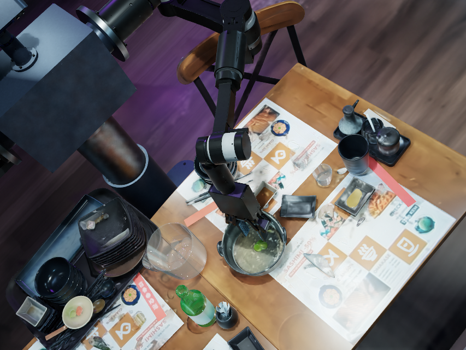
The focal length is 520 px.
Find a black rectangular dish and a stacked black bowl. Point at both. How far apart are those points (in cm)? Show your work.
Black rectangular dish: pixel (302, 208), depth ≈ 144.8 cm
Stacked black bowl: pixel (50, 278), depth ≈ 149.7 cm
Gap across the image ≈ 74.2 cm
Depth gap = 149.7 − 144.8 = 4.9 cm
Straight-line distance = √(gap across the image² + depth gap²) = √(74.2² + 4.9²) = 74.4 cm
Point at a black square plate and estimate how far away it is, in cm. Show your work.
Pixel: (101, 238)
Edge pixels: (81, 241), (129, 214)
Span in the image = √((129 − 81)² + (241 − 214)²) = 55 px
True span ≈ 15.7 cm
Distance = focal length × true span / span in the image = 520 × 15.7 / 55 = 148.4 cm
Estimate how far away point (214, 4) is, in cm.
132.9
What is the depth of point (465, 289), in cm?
196.8
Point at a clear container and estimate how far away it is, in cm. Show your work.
Pixel: (182, 246)
Edge pixels: (154, 231), (197, 274)
Span in the image = √((197 − 154)² + (274 − 231)²) = 61 px
True span ≈ 16.8 cm
Distance = focal length × true span / span in the image = 520 × 16.8 / 61 = 143.2 cm
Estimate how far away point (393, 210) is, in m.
1.379
